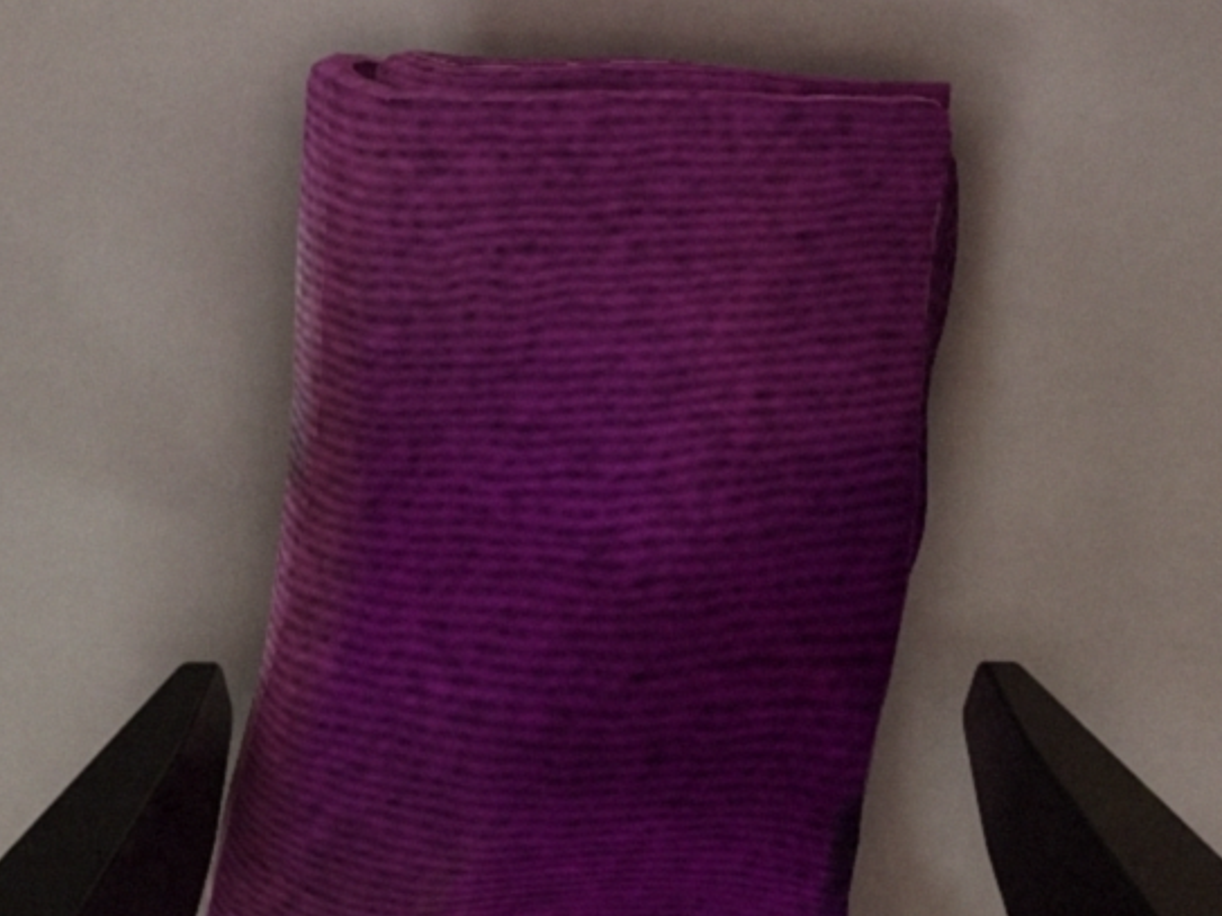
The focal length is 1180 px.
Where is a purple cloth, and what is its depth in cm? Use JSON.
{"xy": [534, 338], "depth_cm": 11.9}
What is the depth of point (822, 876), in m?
0.14
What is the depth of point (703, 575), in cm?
12.7
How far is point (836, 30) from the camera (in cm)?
13.6
